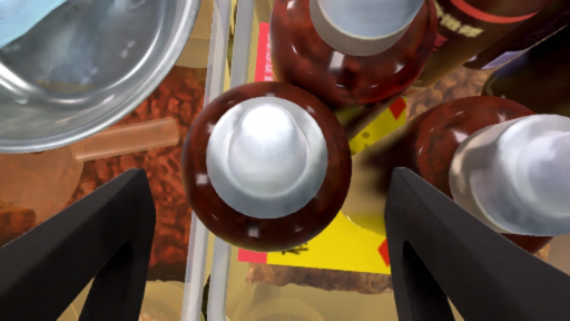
Of pixel <444, 288> and pixel <315, 23>, the more remote from the camera is pixel <315, 23>.
Measured from the camera, pixel <56, 287> is 5.5 cm away.
Relative to the camera, pixel <263, 51> sits at a depth of 27.6 cm.
The distance between the lens and pixel <446, 175> is 11.3 cm.
Going straight from pixel <263, 51> to pixel <79, 27> covers 11.9 cm.
The distance from pixel <444, 288> to pixel <446, 175> is 5.8 cm.
